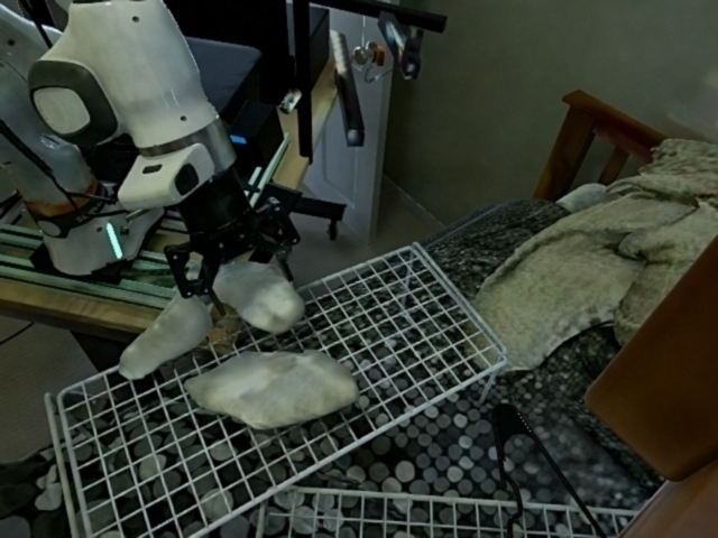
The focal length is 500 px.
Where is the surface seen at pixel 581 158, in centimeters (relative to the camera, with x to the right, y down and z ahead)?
(57.8, -28.7, 130.9)

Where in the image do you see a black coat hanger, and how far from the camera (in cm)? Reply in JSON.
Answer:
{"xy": [502, 429], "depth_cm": 64.7}

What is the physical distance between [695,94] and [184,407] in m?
1.27

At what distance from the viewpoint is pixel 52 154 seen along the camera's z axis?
2.499ft

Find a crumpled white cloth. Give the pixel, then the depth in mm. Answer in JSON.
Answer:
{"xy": [255, 395], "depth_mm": 603}

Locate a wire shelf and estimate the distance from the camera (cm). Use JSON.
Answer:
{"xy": [49, 411], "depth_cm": 59.8}

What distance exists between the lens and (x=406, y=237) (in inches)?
85.97

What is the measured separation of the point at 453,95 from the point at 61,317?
1391mm

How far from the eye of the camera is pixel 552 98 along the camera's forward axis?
145.4 cm

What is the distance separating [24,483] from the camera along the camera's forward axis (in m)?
0.77

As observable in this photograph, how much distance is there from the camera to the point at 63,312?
0.95 meters

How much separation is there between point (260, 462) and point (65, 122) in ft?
1.69

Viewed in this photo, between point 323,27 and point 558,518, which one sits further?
point 323,27

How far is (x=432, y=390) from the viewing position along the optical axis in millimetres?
844

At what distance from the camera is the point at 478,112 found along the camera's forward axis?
5.596 feet

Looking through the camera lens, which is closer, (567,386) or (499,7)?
(567,386)

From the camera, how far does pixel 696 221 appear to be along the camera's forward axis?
94.7 cm

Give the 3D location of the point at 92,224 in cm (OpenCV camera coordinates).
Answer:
(-46.6, -7.8, 88.2)

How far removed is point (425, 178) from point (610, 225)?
1134 millimetres

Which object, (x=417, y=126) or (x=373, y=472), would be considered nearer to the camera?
(x=373, y=472)

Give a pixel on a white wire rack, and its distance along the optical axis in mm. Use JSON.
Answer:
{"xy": [264, 506], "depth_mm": 573}
